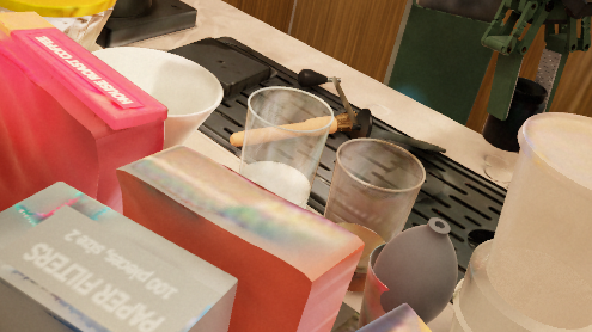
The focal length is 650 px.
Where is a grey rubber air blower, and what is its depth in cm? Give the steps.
Location: (410, 258)
Opposite edges: (380, 281), (457, 264)
Span in the image = sqrt((457 - 380)^2 + (281 - 264)^2) = 79 px
Physical span ≈ 4.6 cm
Depth = focal length * physical span / span in the image = 650 * 4.6 / 79 = 37.8 cm
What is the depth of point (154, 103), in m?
0.344
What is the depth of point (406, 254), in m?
0.374
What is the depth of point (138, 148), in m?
0.339
